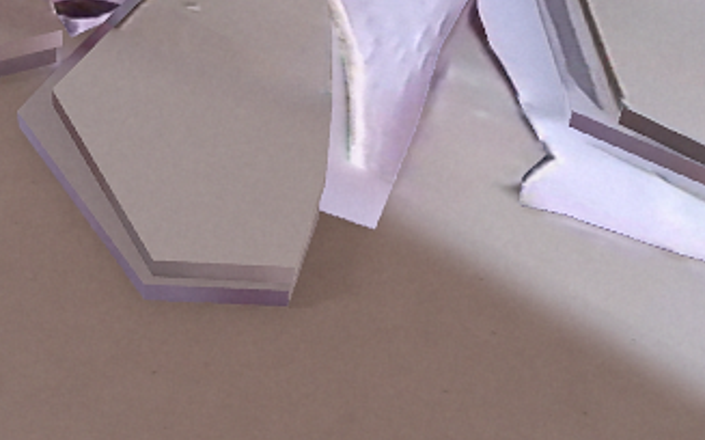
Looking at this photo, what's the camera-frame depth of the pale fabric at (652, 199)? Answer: 107.9 cm
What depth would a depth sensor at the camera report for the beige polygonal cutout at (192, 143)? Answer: 101.4 cm
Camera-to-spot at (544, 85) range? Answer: 117.3 cm
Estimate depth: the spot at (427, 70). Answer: 117.0 cm
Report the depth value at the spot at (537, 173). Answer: 108.5 cm
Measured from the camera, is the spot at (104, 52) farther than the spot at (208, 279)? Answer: yes
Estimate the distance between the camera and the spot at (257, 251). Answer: 93.8 cm
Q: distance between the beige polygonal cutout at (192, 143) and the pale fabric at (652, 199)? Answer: 36.2 cm
